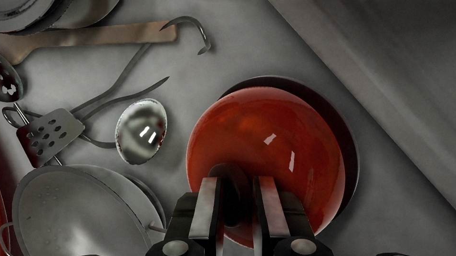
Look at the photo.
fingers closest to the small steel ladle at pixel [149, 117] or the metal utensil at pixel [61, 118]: small steel ladle
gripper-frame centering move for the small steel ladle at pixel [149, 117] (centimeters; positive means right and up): [-4.5, 1.5]
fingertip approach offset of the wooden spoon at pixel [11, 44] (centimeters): 10.9
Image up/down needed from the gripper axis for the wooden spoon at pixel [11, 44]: up
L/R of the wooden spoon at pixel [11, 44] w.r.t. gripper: left
